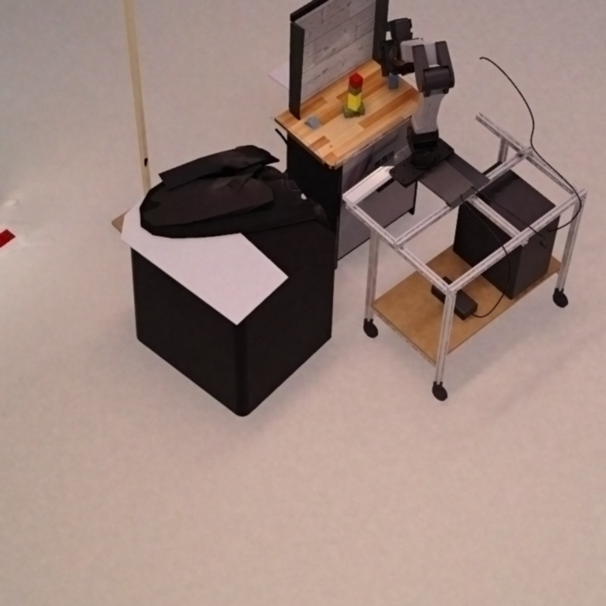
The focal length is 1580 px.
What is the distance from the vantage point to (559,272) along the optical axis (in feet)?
15.660

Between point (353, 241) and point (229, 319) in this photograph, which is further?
point (353, 241)

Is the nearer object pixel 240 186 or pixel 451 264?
pixel 240 186

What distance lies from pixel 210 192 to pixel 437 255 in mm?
769

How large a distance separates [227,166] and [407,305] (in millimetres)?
683

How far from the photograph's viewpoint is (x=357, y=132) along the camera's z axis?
458.3 centimetres

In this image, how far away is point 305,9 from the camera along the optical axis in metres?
4.348

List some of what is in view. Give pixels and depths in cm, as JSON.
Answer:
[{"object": "black jacket", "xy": [207, 185], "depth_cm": 446.0}]

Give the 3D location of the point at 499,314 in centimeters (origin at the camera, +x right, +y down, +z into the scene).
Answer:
(58.2, 3.4, 466.8)

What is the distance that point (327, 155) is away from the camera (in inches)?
178.35

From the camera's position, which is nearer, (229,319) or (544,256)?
(229,319)

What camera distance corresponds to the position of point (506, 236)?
4508mm

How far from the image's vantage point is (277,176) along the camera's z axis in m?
4.475

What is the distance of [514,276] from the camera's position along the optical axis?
4.592 metres

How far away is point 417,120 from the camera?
4.338 meters

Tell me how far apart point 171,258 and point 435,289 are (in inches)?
32.21

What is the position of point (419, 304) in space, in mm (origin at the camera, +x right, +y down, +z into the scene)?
(345, 4, 4677)

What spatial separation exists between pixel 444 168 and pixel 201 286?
780mm
